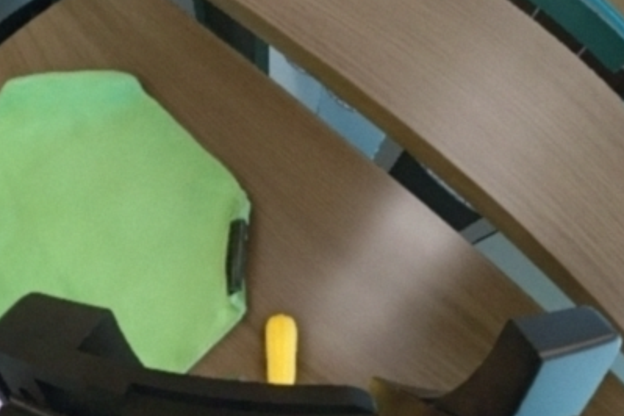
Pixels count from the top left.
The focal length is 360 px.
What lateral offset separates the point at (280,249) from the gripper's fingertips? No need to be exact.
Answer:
left 0.02 m
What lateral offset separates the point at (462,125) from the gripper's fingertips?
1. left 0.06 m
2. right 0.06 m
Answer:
2
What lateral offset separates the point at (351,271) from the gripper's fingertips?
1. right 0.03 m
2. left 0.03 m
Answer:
1
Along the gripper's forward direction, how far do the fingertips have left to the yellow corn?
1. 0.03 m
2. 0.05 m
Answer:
2
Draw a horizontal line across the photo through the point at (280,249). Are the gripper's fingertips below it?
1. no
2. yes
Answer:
2
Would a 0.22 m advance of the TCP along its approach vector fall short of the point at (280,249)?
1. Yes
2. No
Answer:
2
